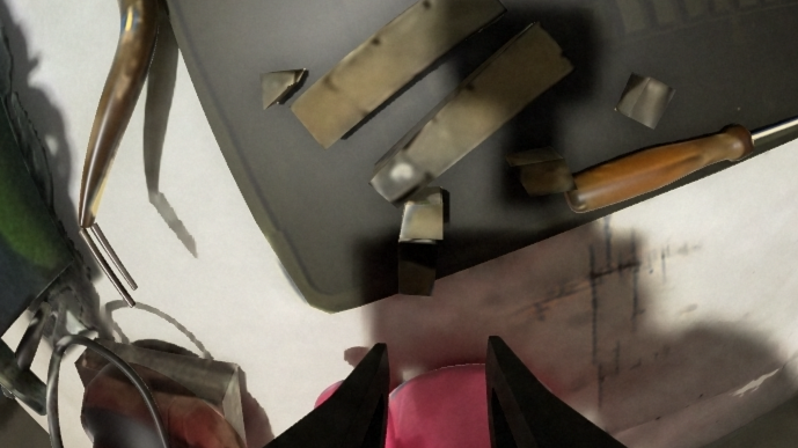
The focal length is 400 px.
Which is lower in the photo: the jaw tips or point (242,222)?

The jaw tips

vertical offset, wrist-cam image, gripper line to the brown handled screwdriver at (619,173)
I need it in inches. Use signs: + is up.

+1.7

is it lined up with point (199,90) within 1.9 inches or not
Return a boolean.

False

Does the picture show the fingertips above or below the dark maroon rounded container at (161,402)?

Above

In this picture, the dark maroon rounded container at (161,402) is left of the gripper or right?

left

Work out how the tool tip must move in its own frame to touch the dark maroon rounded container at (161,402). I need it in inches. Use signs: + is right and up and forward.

-5.1, -2.1, +0.3

